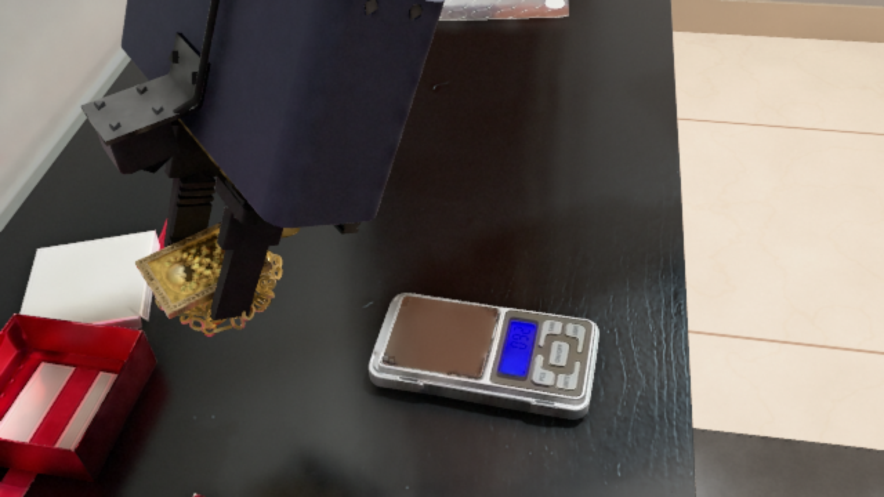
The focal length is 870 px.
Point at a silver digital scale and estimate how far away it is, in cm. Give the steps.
Location: (452, 363)
Endpoints: (378, 335), (593, 371)
Apparent size = √((593 - 378)² + (371 - 335)²) = 218 px
True size ≈ 11.8 cm
Distance = focal length × true size / apparent size = 870 × 11.8 / 218 = 47.1 cm
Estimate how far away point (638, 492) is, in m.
0.420
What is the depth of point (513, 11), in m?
0.748
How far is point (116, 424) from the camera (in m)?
0.447
